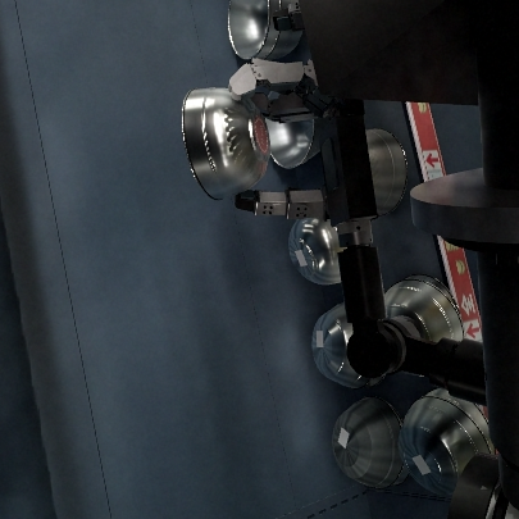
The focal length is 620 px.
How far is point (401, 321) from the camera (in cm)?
80.6
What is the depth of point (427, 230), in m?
0.29
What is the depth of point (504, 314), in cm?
30.5
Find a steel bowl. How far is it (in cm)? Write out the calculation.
Pixel: (224, 158)
Opposite edges: (218, 88), (235, 194)
Apparent span = √((235 − 218)² + (194 − 88)²) = 107 px
Actual span ≈ 12.9 cm
Depth = focal length × actual span / apparent span = 620 × 12.9 / 107 = 74.7 cm
